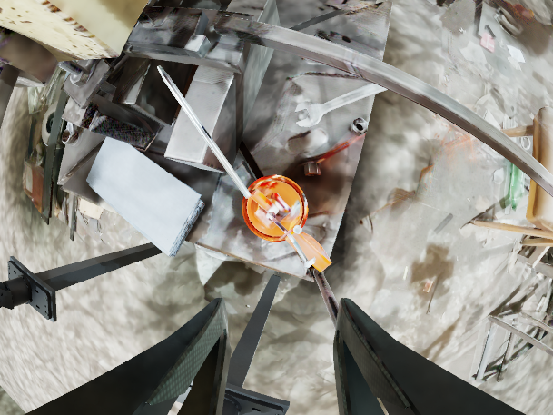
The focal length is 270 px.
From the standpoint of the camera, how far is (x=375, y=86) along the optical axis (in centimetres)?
33.6

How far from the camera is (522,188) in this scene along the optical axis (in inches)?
36.84

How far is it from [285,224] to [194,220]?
154 millimetres

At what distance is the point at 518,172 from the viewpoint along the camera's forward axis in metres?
0.952

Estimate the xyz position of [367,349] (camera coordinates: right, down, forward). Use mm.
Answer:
(23, 35, 57)

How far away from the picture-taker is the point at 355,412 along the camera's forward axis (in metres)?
0.065

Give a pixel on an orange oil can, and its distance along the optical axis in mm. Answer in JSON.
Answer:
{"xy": [275, 202], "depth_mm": 256}

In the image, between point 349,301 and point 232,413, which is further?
point 232,413

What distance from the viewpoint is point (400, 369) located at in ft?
0.151

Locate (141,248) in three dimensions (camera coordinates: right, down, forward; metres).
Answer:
(-0.519, 0.152, 0.917)

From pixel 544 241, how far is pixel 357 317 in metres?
1.305

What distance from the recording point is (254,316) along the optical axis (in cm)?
68.2

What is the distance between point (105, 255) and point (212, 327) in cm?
85.5

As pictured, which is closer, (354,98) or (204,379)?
(204,379)

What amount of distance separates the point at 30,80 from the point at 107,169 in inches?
10.86

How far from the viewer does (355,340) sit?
2.59 inches

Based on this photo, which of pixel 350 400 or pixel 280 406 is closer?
pixel 350 400

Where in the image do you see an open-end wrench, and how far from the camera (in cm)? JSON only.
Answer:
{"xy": [316, 115], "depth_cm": 34.6}

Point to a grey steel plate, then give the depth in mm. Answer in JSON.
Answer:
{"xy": [120, 169], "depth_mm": 352}

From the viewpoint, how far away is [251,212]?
0.274 metres

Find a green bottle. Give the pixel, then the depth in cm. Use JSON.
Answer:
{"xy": [518, 181], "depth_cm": 95.1}
